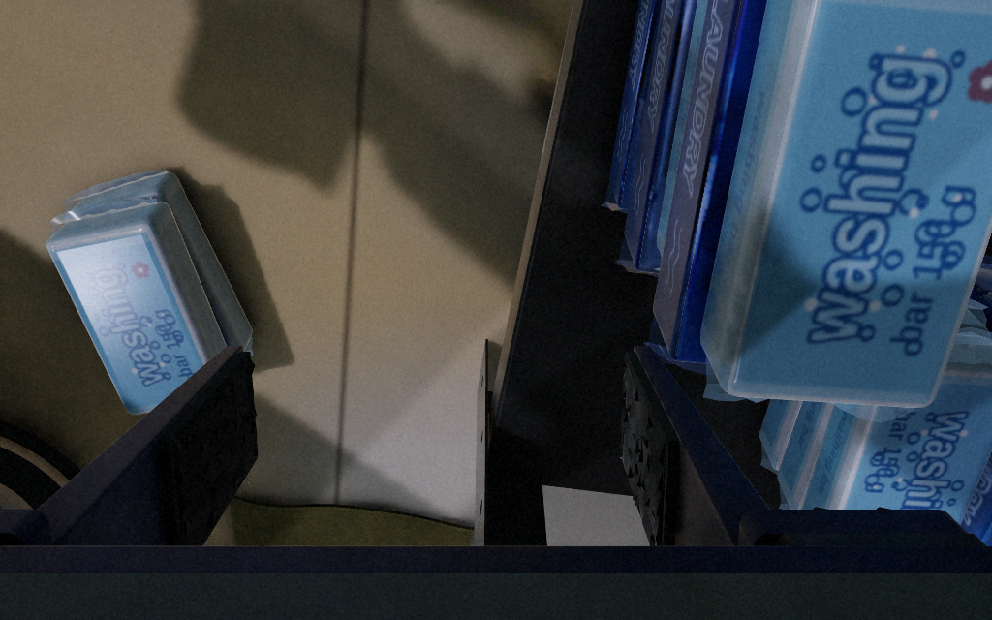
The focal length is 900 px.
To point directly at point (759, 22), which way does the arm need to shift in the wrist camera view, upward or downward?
Up.
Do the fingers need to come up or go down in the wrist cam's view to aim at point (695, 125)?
Up.
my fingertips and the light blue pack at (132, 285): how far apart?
~25.8 centimetres.
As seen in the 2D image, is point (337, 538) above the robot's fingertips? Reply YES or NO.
NO.
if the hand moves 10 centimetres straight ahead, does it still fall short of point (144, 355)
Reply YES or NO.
YES.
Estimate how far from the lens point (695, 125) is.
~22.4 centimetres.
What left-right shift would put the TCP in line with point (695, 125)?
6.2 centimetres to the right.
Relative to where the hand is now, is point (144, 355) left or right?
Left.
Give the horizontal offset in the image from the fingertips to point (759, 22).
7.0 centimetres to the right.
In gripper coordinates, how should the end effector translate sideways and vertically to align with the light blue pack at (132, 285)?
15.1 centimetres to the left and 2.1 centimetres down.
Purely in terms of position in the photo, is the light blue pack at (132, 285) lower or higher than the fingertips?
Higher.
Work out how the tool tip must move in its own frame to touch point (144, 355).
15.2 centimetres to the left, 5.7 centimetres down and 21.7 centimetres forward.
